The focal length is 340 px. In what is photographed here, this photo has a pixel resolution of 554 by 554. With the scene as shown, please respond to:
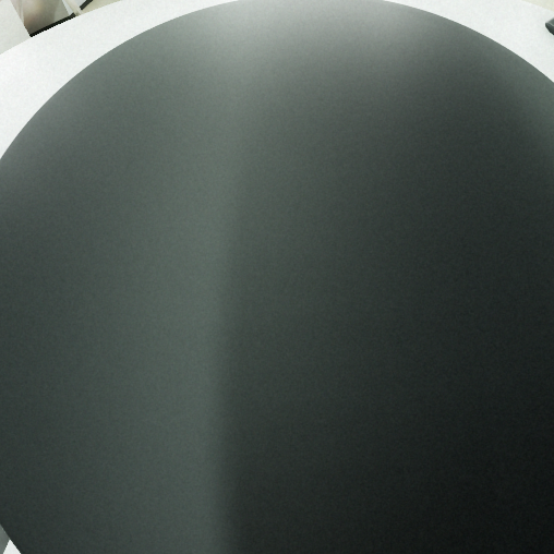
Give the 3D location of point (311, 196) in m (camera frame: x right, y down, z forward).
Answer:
(0.003, -0.006, 0.025)

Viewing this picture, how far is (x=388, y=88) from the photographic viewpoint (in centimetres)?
2.9

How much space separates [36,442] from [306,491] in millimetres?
20

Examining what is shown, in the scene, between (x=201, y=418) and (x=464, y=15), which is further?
(x=464, y=15)

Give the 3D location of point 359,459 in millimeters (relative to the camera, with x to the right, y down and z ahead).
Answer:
(5, 11, 17)

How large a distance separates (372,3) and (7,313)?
0.06 meters

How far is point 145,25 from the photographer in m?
0.31

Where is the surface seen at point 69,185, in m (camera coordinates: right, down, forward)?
(-0.021, -0.009, 0.028)

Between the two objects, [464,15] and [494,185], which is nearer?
[494,185]

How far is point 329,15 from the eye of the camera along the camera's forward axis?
0.04 metres

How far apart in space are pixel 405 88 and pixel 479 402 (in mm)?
30

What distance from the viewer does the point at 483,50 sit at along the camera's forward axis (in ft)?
0.11

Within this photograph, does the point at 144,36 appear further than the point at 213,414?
Yes

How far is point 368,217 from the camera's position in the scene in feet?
0.08

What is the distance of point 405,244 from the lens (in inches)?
0.88

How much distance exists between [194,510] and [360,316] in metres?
0.02

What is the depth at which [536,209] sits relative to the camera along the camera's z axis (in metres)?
0.02

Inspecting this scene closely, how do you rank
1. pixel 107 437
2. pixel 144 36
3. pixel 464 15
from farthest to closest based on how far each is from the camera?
1. pixel 464 15
2. pixel 144 36
3. pixel 107 437

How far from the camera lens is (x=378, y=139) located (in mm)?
27

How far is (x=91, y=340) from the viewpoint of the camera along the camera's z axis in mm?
22

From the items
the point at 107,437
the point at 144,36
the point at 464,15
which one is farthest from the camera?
the point at 464,15
